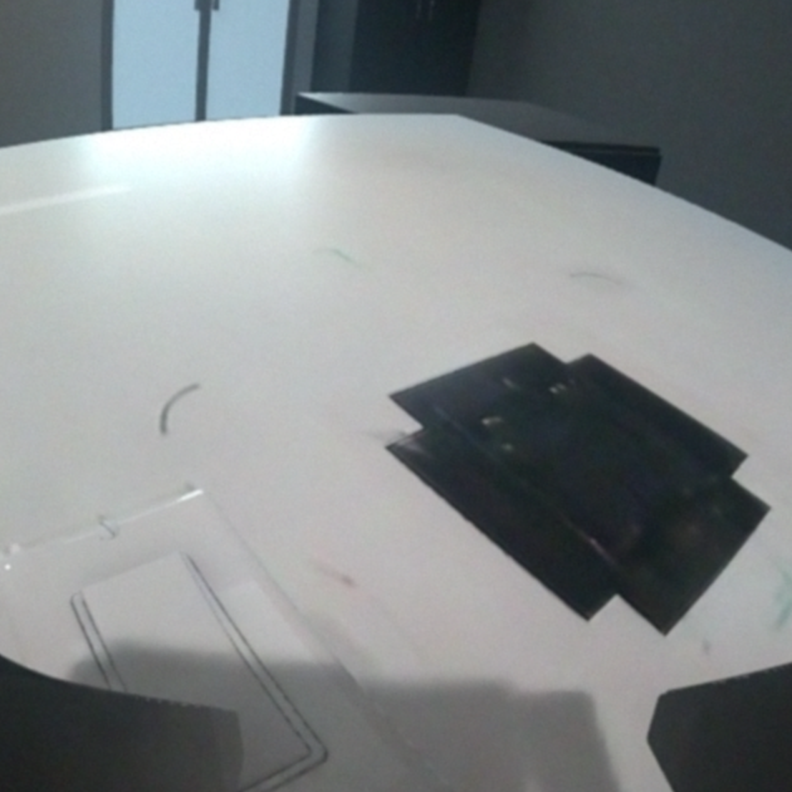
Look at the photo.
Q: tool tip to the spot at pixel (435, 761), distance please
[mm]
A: 57
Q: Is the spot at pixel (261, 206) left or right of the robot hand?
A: left
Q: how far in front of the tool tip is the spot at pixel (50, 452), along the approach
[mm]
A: 123
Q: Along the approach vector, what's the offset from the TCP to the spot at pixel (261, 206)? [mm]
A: 396
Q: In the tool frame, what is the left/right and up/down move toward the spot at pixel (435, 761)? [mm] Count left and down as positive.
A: (-2, 44)
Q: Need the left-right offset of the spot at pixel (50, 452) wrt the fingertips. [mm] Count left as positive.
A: 135
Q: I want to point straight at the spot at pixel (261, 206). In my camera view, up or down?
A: up
